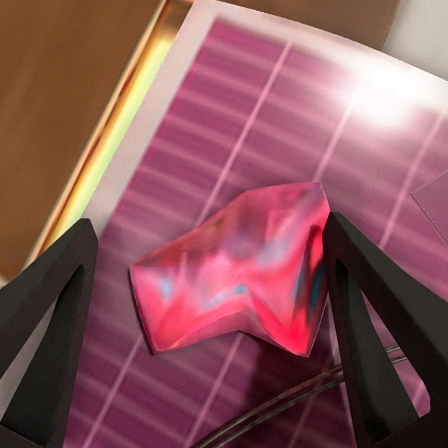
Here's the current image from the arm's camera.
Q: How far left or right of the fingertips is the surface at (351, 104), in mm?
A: 54 right
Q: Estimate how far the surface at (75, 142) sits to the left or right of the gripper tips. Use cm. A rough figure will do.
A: 5 left
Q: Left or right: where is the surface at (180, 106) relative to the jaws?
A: left
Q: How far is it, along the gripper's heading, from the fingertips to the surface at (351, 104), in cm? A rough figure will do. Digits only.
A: 4
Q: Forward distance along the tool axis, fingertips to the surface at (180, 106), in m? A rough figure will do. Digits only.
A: 0.04
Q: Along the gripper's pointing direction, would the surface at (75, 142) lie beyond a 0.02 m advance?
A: yes
